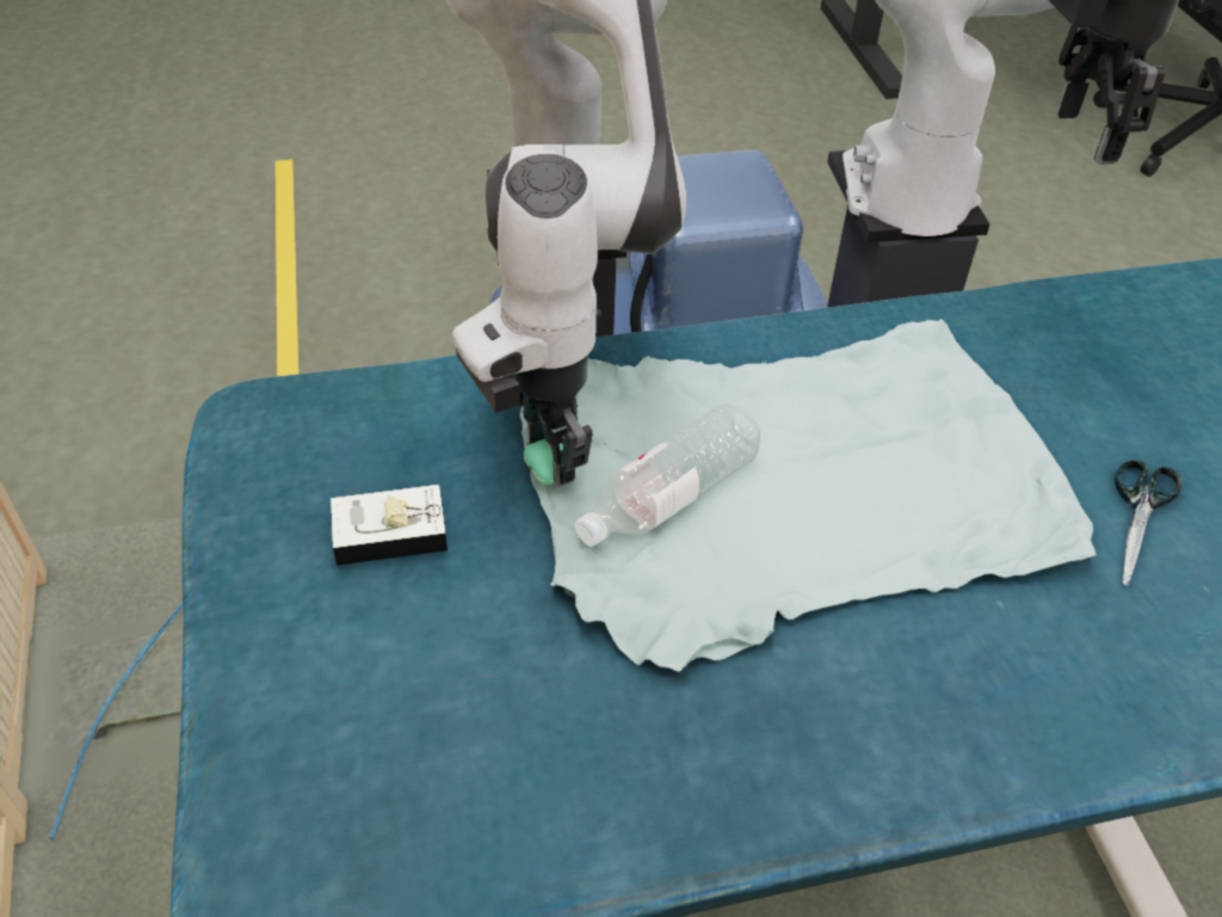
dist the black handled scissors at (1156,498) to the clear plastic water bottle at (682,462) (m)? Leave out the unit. 0.512
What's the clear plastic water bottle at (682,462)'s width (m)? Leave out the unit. 0.068
